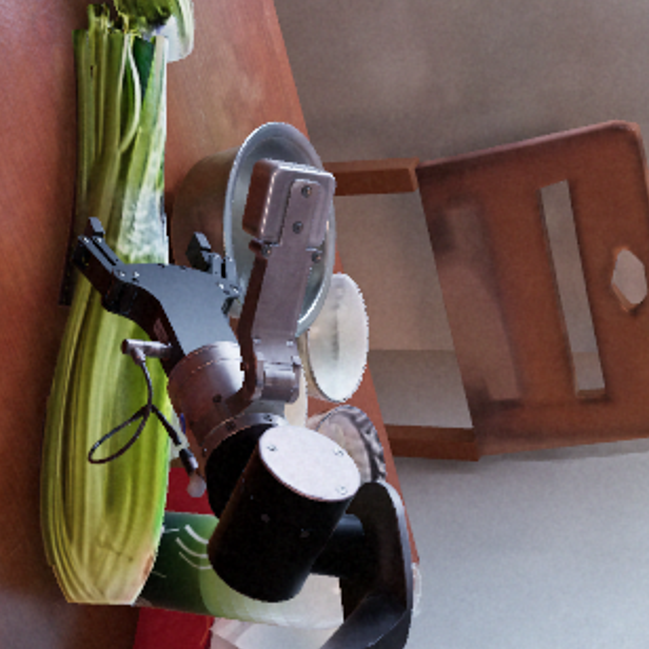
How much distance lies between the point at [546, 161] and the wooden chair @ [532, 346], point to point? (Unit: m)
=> 0.27
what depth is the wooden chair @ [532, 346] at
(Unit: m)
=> 1.84
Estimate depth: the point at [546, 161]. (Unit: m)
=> 1.70
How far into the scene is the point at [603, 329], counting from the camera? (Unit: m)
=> 1.81
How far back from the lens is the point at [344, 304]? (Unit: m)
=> 1.20
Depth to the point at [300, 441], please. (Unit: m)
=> 0.72
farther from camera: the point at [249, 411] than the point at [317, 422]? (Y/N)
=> N
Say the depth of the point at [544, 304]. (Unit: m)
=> 1.80
